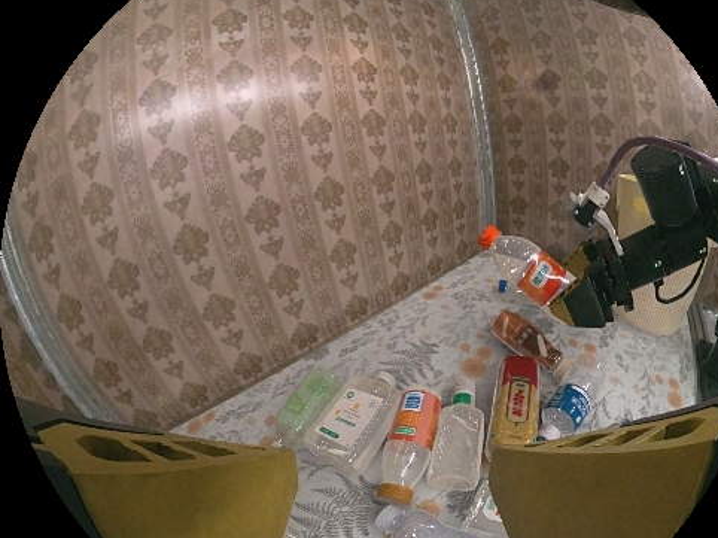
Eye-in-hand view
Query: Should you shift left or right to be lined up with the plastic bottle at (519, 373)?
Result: I'd say right.
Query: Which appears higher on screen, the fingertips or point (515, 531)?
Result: In the image, the fingertips appear higher than point (515, 531).
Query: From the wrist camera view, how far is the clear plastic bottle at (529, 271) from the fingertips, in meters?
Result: roughly 0.268 meters
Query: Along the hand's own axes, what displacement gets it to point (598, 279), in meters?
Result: Move 0.207 meters right, 0.075 meters up and 0.129 meters forward.
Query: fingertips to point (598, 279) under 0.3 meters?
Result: Yes.
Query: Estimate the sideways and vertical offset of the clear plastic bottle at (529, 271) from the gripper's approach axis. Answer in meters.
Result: You'd move 0.161 meters right and 0.092 meters up.
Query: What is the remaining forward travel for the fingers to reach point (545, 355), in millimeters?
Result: 306 millimeters more.
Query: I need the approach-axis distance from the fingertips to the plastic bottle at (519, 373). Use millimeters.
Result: 255 millimeters in the pointing direction.
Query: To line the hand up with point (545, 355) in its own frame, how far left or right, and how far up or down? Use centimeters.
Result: To center point (545, 355) on the tool axis, the gripper moves 26.3 centimeters right and 2.3 centimeters down.
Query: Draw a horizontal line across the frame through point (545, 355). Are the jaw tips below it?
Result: Yes.
